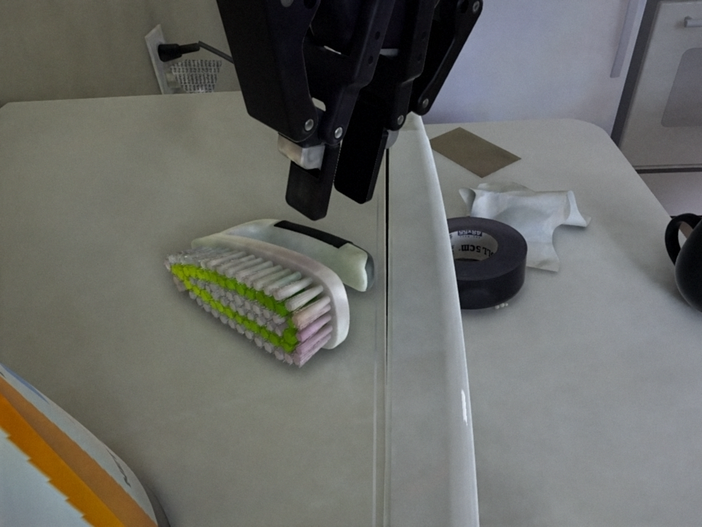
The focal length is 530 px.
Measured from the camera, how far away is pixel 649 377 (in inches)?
23.21

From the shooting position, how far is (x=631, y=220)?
0.81 metres

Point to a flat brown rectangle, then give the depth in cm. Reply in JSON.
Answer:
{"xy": [455, 146], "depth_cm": 103.4}

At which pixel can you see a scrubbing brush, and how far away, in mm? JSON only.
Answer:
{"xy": [265, 280], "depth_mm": 217}

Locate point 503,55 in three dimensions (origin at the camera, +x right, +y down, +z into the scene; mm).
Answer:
(460, -629, 1606)

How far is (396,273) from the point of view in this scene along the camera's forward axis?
0.905 ft

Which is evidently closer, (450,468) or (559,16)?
(450,468)

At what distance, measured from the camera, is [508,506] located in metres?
0.49

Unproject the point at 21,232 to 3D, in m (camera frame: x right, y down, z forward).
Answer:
(-0.205, -0.019, 0.331)

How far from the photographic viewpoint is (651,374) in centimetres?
59.3

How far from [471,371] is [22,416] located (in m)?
0.57

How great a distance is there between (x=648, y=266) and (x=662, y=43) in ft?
4.05

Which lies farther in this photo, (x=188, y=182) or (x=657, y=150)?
(x=657, y=150)

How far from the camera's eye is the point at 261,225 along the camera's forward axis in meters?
0.29

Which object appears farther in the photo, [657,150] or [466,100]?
[657,150]

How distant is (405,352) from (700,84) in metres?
1.91

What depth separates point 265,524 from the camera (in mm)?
180

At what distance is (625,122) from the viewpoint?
5.899 feet

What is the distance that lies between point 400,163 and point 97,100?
1.026ft
